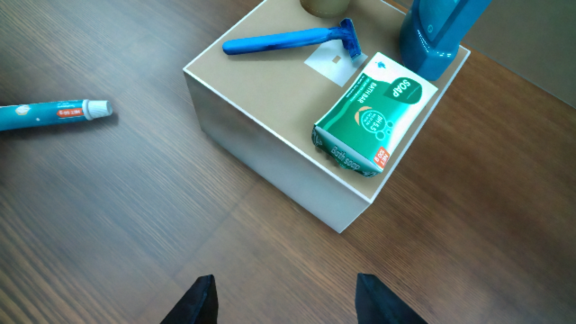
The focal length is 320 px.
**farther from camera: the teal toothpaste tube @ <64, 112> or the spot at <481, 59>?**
The spot at <481, 59>.

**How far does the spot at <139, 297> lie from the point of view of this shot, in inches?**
Around 11.1 inches.

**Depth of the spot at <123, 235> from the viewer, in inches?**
Around 11.8 inches.

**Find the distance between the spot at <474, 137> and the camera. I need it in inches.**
Around 15.0 inches.

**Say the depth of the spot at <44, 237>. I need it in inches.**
Around 11.6 inches.

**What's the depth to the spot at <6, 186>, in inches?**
Around 12.2 inches.

